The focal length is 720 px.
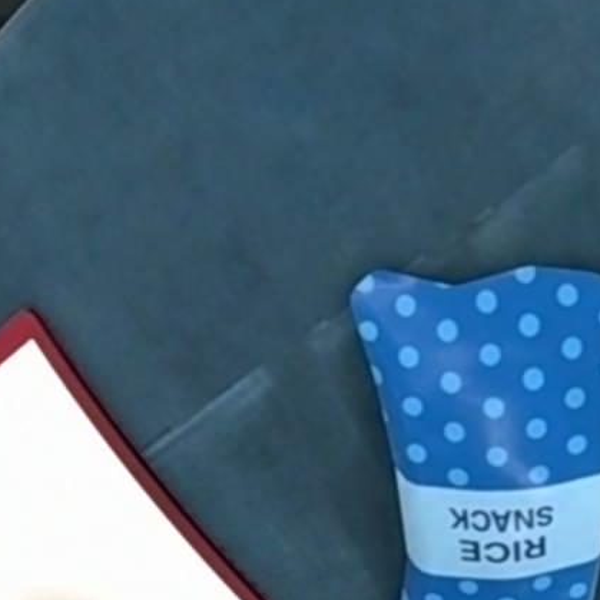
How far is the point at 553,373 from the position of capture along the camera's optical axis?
14.9 centimetres

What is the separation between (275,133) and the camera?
16.3 centimetres

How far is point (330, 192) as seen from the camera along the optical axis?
164mm

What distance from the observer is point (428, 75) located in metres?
0.151

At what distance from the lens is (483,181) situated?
6.10 inches

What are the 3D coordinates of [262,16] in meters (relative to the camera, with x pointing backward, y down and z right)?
(-0.156, -0.064, -0.010)

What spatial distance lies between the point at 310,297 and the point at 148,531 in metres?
0.086

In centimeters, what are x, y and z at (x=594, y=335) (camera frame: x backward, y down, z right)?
(-14.9, 0.9, 6.4)

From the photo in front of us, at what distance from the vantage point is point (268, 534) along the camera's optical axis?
7.63 inches

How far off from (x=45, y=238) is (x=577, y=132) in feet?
0.448

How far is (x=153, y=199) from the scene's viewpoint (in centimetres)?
17.5

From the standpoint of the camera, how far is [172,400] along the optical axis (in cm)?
18.8

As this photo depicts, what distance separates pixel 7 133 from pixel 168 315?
0.064 metres

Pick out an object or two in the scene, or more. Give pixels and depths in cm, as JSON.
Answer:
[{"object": "blue snack packet", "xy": [490, 490], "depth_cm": 15.5}]
